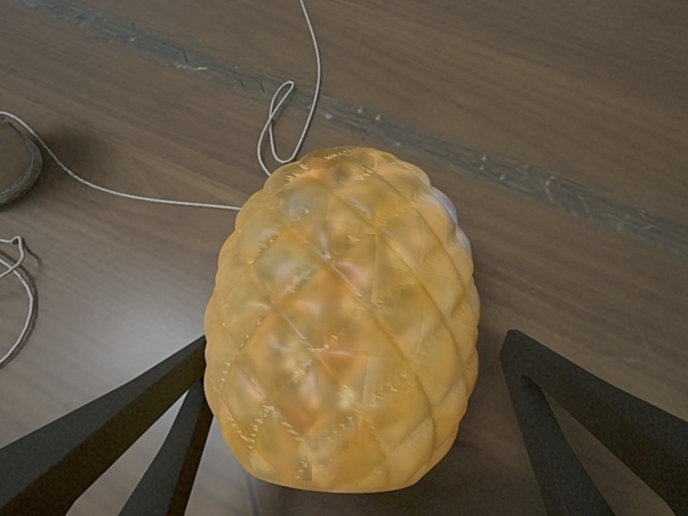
Input: What's the range from the camera to the loose white string located at (5,274) in meters?
Output: 0.155
Input: Pick the farther one: pixel (158,320) or pixel (305,140).
Output: pixel (305,140)
Input: Roughly how far is the loose white string located at (5,274) from pixel (603,278) in the actual scene in meters?
Output: 0.289
Input: Assess if pixel (125,387) is at a larger distance from the camera than pixel (523,272).
Output: No.
Input: How do pixel (603,278) and pixel (312,49) compare, which is closer to the camera?
Output: pixel (603,278)
Input: How much distance separates the camera from pixel (244,128) in meters?
Output: 0.194
